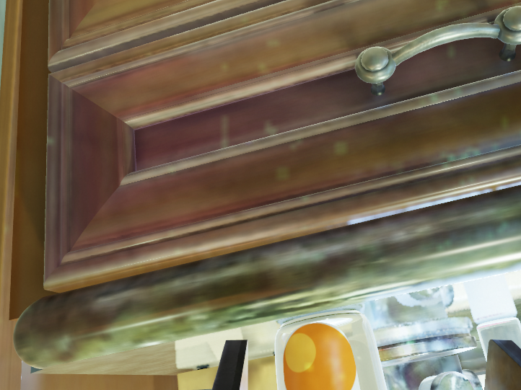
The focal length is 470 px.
> how far till the fingertips are even with pixel [136, 61]
Report lengths in millimeters. Format: JSON
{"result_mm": 182}
> Robot, how far up or down in your own frame do you need to shift to line up with pixel [136, 61], in millimeters? Format: JSON Count down as positive.
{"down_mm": -125}
> What translation, sideways and vertical only, points the jaws at pixel [468, 129], in millimeters? Format: JSON Count left and down as positive.
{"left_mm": -73, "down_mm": -79}
> Moving forward 200 mm along where it's aimed, does the hand stay short of pixel [468, 129]? Format: JSON
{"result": false}
> How far do the fingertips need to slide left or right to match up with pixel [136, 61], in millimeters? Format: JSON Positive means left.
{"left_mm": 124}
